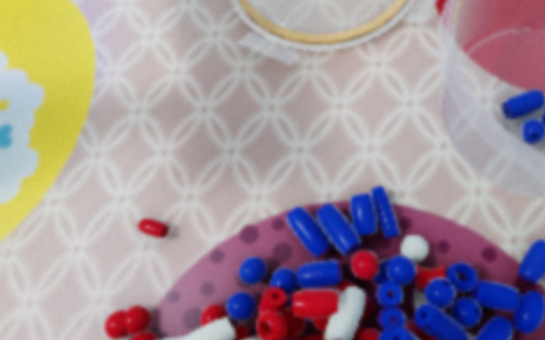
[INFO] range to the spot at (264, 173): 0.262 m.
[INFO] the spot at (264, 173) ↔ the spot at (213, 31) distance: 0.120 m.
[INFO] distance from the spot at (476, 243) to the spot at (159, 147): 0.218 m.
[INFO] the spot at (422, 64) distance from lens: 0.260 m.
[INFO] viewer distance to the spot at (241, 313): 0.218 m.
